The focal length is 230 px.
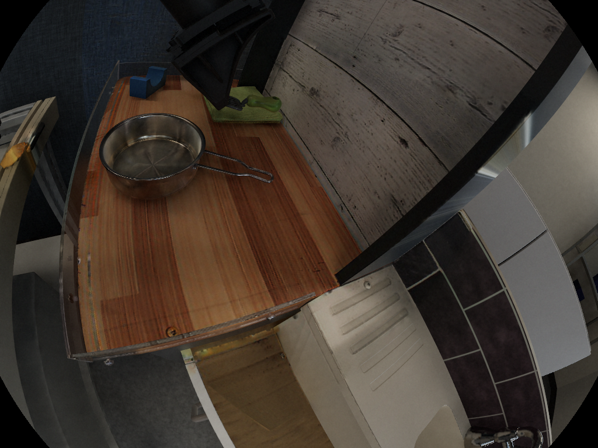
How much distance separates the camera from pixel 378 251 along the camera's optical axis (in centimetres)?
15.8

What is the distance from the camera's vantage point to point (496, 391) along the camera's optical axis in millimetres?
129

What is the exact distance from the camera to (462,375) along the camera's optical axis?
0.545ft

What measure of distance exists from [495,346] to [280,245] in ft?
0.758

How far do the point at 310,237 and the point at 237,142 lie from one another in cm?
14.2

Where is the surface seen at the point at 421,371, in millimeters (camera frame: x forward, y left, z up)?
(172, -120, -144)

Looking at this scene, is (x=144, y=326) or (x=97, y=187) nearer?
(x=144, y=326)

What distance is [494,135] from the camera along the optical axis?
8.1 cm

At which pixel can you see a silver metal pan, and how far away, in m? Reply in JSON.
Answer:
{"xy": [175, 155], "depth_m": 0.202}

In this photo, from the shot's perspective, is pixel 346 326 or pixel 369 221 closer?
pixel 346 326

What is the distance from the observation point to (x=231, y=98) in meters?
0.250

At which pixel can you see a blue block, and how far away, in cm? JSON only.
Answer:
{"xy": [156, 77], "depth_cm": 24.9}

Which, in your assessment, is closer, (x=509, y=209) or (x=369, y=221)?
(x=369, y=221)

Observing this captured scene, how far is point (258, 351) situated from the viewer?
0.792ft

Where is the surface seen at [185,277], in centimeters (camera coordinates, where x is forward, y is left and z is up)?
(14.5, 7.9, -3.8)

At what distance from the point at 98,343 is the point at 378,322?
219 mm

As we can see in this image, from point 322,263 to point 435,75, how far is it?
0.188 m

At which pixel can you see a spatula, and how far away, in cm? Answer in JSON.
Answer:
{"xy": [267, 102], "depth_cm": 25.6}

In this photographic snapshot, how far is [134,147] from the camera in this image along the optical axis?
18.5 centimetres

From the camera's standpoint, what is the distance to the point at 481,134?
0.117 m
